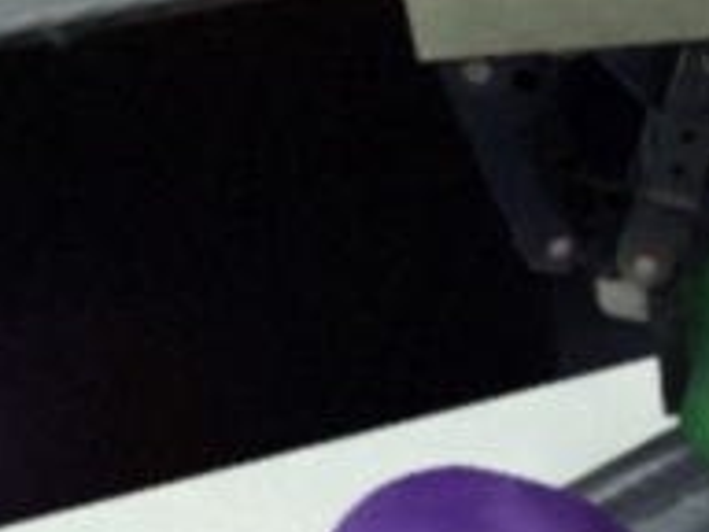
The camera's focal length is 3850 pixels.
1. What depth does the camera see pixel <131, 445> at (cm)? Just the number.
266
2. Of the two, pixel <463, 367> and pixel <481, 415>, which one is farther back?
pixel <463, 367>
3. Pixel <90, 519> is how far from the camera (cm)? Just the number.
102
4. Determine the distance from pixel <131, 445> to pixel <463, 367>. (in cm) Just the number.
25
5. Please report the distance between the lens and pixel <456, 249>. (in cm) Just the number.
271
